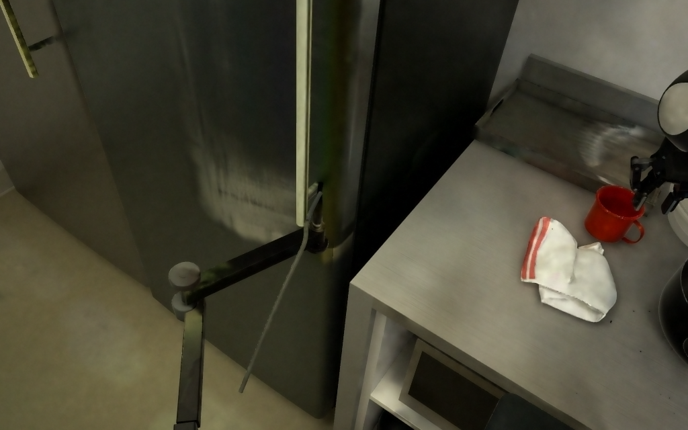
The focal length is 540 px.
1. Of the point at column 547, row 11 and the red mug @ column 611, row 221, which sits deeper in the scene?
point at column 547, row 11
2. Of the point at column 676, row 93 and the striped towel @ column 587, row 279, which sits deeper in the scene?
striped towel @ column 587, row 279
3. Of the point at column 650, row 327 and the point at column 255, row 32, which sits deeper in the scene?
point at column 650, row 327
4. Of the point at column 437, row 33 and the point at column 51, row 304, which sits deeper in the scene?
point at column 51, row 304
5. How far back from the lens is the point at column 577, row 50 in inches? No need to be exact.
51
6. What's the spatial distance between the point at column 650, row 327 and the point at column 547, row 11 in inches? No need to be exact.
30
